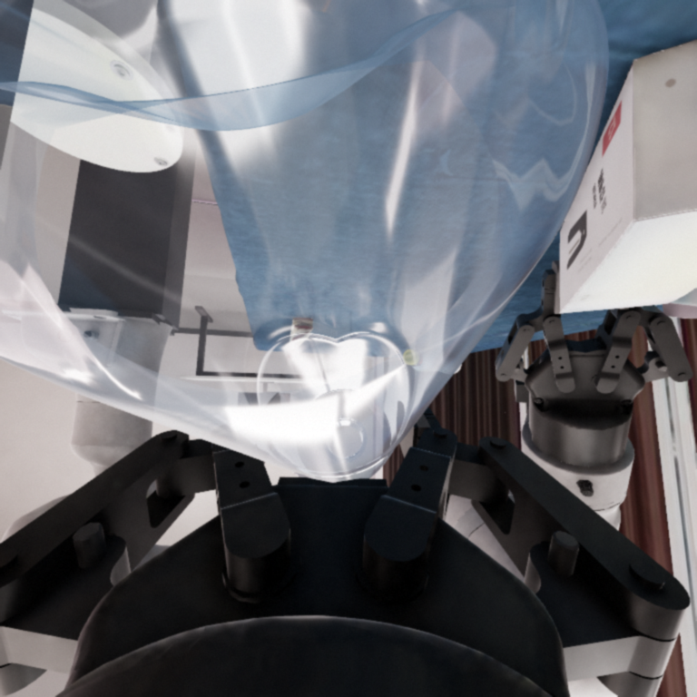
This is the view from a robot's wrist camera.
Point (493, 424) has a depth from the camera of 104.3 centimeters.
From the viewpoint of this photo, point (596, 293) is 17.3 centimeters away.
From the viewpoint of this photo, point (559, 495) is 8.2 centimeters away.
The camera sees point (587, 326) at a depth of 52.5 centimeters.
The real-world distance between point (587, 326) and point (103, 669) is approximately 66.1 centimeters.
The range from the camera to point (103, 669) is 2.9 centimeters.
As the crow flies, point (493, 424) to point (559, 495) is 107.7 centimeters.
